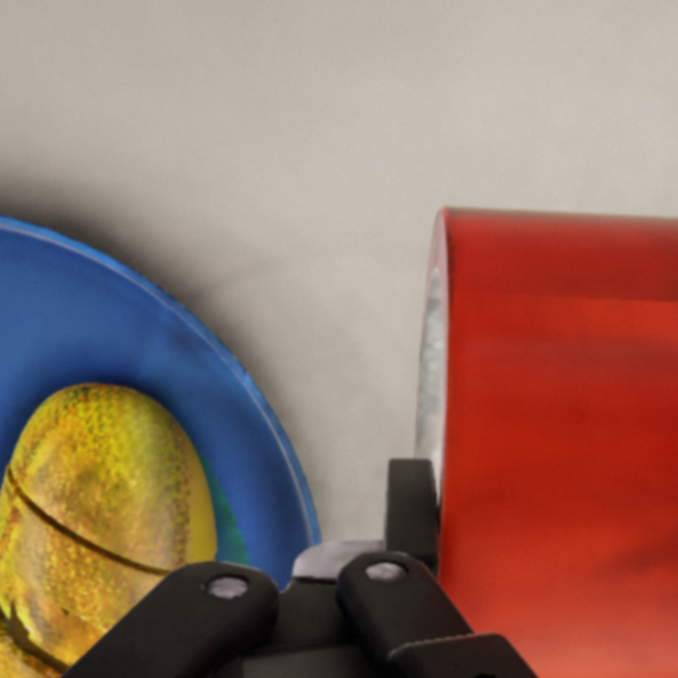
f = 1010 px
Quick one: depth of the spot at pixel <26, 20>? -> about 31.7 centimetres
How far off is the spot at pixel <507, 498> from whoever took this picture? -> about 13.9 centimetres
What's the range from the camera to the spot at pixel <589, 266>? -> about 15.5 centimetres
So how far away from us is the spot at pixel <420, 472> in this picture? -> about 15.6 centimetres
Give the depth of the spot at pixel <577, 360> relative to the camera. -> about 14.4 centimetres
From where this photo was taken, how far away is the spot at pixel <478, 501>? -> about 14.0 centimetres
